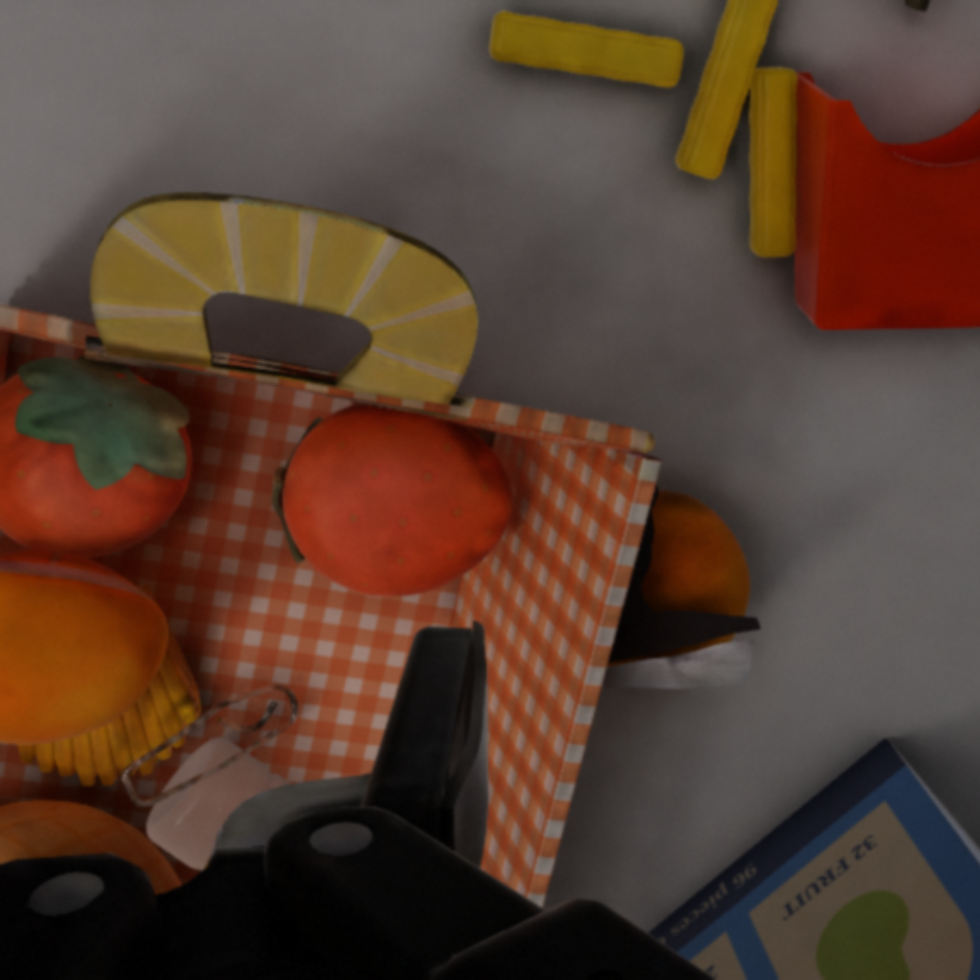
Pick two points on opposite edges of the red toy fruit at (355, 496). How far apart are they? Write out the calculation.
Actual size ≈ 6.1 cm
Edges: (274, 480), (506, 527)
Apparent size = sqrt((506 - 274)^2 + (527 - 480)^2) = 237 px
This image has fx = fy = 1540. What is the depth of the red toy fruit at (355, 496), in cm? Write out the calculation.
Distance from the camera = focal length * actual size / apparent size = 1540 * 6.1 / 237 = 39.6 cm
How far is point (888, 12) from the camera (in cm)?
44.0
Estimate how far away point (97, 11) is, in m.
0.40
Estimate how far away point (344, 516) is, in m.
0.39
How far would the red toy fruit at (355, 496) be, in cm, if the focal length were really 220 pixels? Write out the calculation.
Distance from the camera = focal length * actual size / apparent size = 220 * 6.1 / 237 = 5.7 cm
